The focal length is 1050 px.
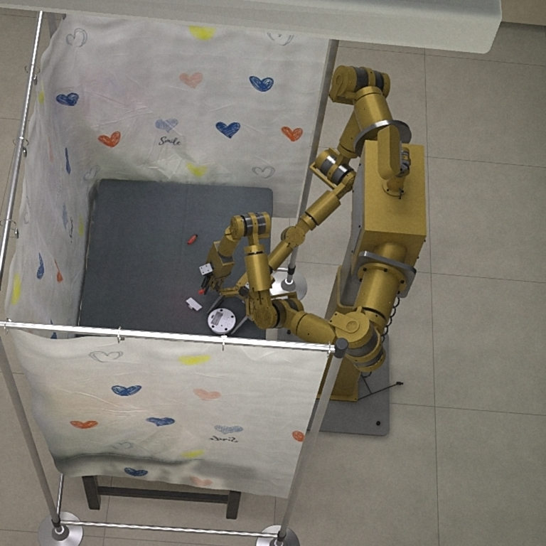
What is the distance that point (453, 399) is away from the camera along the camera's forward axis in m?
4.076

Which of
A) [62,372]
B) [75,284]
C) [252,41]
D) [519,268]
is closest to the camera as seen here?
[62,372]

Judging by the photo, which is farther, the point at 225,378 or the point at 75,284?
the point at 75,284

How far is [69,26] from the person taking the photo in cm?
286.8

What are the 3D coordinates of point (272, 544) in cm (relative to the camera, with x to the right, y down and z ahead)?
(-0.1, 95.9, 369.8)

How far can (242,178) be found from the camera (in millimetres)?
3584

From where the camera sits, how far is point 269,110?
3.269 meters

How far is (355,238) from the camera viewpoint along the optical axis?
2993mm

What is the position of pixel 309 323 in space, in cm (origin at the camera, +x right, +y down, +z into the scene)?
(10.2, 14.2, 291.5)

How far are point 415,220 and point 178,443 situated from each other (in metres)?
0.911

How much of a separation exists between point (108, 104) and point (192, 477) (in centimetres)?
116.4

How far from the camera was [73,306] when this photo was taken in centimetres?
324.4

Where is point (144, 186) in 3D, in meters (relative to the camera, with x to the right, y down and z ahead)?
(-0.437, -0.294, 3.566)

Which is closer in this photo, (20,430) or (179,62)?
(179,62)

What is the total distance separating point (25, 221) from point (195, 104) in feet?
2.792

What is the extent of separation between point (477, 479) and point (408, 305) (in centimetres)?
76.2

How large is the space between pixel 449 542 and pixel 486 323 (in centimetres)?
93.0

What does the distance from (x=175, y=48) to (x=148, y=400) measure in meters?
1.034

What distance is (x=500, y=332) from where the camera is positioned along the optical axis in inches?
167.04

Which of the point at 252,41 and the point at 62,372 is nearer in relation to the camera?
the point at 62,372

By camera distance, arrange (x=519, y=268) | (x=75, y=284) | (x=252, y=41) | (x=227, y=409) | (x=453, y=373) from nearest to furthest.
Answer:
1. (x=227, y=409)
2. (x=252, y=41)
3. (x=75, y=284)
4. (x=453, y=373)
5. (x=519, y=268)

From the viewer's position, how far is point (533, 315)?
4295 mm

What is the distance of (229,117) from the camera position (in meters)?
3.304
